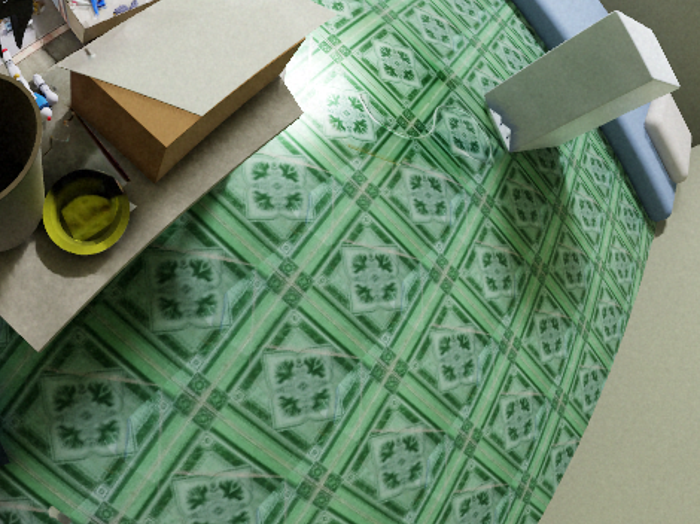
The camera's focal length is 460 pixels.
Between point <606, 483> and point <51, 3>, the object deeper in the scene is point <606, 483>.
Between point <571, 481> and the cardboard box at <116, 115>, the object deeper in the scene is point <571, 481>.
Between point <624, 344> and point <3, 33>, the object deeper in the scene is point <624, 344>.
